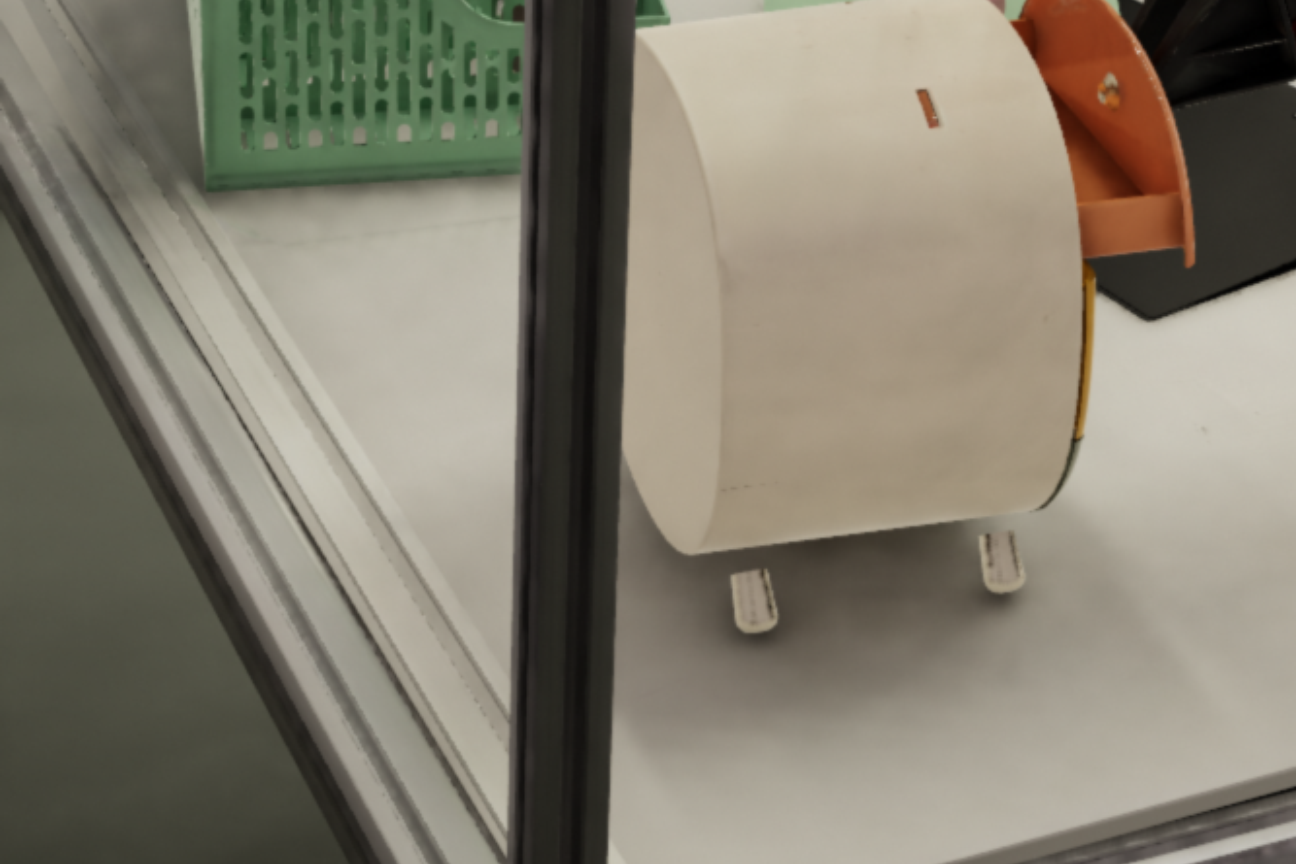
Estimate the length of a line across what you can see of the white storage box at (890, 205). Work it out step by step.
Actual span ≈ 23.9 cm
Edge pixels: (865, 0), (931, 523)
Span in the image = sqrt((931 - 865)^2 + (523 - 0)^2) = 527 px
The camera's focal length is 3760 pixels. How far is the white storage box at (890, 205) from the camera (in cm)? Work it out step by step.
Depth = focal length * actual span / span in the image = 3760 * 23.9 / 527 = 170.5 cm
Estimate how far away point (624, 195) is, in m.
1.283
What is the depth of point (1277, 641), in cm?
172.2
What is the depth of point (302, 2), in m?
2.040
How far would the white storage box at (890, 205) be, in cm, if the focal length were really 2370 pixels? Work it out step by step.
Depth = focal length * actual span / span in the image = 2370 * 23.9 / 527 = 107.5 cm
